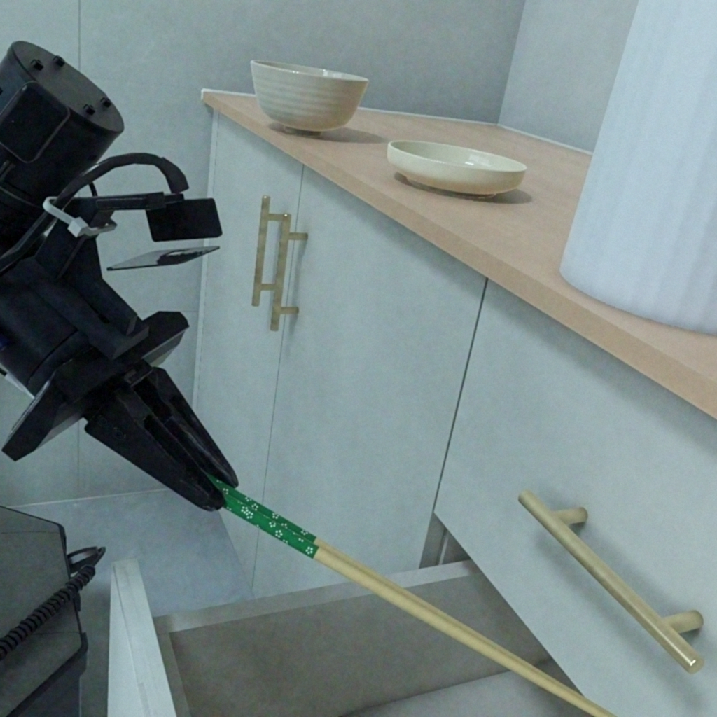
The depth of the cream ribbed deep bowl at (328, 103) is 0.879 metres.
The distance from the camera to the cream shallow dish at (505, 174) is 0.690 metres.
Measured from the camera, pixel (334, 233) is 0.816 metres away.
From the look of it, pixel (312, 154) is 0.812 metres from the camera.
